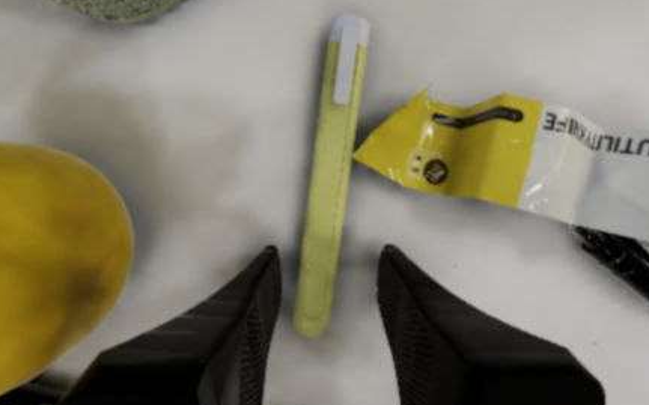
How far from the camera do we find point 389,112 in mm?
122

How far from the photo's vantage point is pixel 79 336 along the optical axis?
0.303 feet

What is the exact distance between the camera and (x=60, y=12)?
0.119 meters

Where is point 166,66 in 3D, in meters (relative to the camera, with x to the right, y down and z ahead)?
(-0.063, -0.055, 0.120)

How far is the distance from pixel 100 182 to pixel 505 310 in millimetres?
162

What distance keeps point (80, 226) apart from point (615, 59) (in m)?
0.210

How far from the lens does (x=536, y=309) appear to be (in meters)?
0.125

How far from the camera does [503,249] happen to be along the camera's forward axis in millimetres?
124

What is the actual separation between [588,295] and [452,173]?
0.081 meters

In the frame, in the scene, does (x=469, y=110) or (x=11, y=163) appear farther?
(x=469, y=110)

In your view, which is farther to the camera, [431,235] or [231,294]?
[431,235]

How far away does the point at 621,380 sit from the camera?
126 mm

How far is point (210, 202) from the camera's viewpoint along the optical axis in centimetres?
12.2

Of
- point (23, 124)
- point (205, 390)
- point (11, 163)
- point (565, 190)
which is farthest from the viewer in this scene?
point (23, 124)

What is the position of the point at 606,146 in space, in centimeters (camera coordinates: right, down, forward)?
(10.3, -2.0, 10.4)

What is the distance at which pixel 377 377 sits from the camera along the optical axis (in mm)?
124

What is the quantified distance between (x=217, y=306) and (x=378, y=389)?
0.294ft
